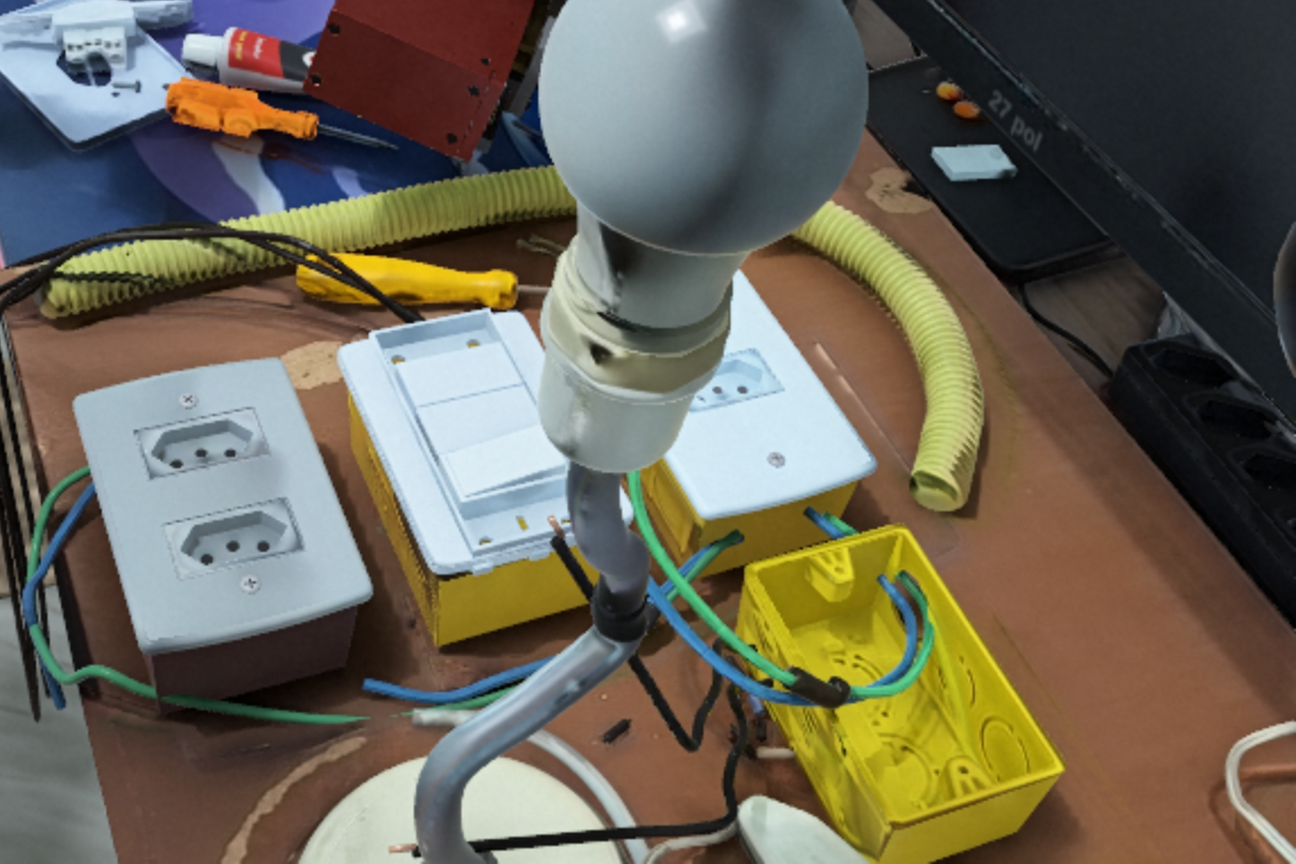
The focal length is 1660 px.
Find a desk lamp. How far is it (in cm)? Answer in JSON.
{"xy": [681, 116], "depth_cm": 28.5}
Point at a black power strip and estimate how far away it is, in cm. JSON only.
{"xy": [1227, 464], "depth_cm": 69.8}
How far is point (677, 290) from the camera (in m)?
0.328
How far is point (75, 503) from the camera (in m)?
0.629
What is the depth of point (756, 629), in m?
0.594
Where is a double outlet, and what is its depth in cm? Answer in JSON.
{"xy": [286, 595], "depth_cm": 55.3}
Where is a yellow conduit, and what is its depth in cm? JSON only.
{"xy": [932, 317], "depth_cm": 73.3}
